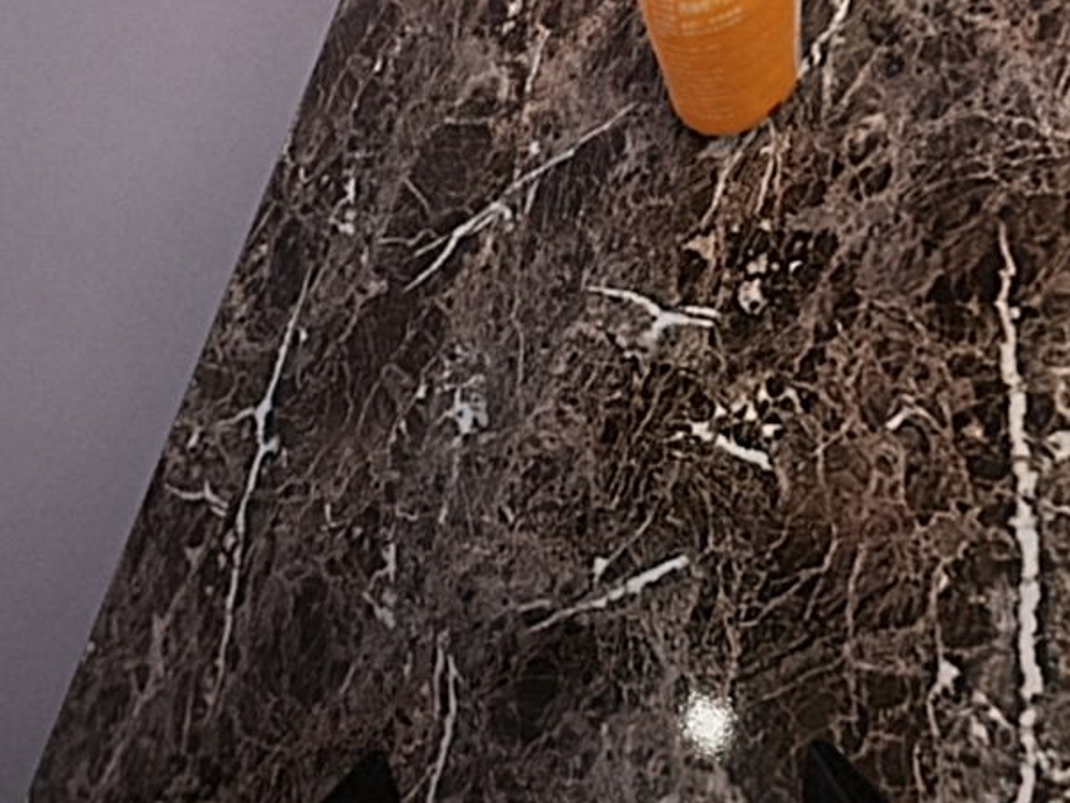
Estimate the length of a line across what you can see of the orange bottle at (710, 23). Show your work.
True size ≈ 6.6 cm
Endpoints: (644, 23), (800, 23)
Size in the image = 800 − 644 = 156 px
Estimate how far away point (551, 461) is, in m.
0.27
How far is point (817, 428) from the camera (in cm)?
22.6
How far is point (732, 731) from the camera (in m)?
0.22
